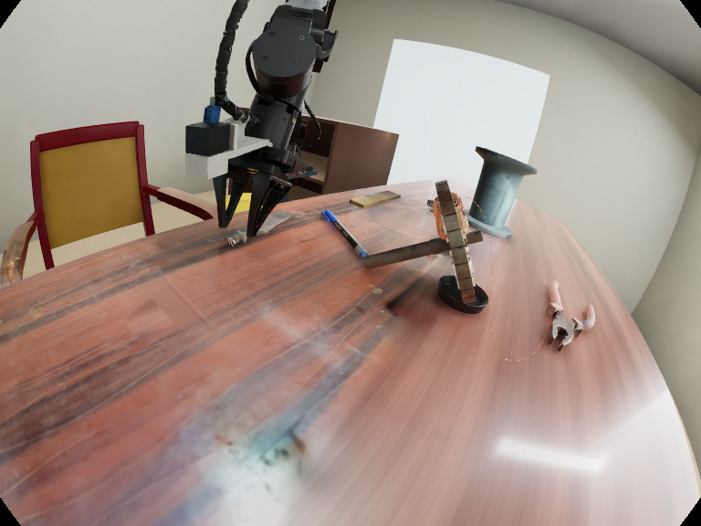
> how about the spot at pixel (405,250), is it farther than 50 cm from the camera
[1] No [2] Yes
1
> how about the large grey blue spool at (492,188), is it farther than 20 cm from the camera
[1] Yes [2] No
1
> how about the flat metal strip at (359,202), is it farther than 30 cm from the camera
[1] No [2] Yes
2
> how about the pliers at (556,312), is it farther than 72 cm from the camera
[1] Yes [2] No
2
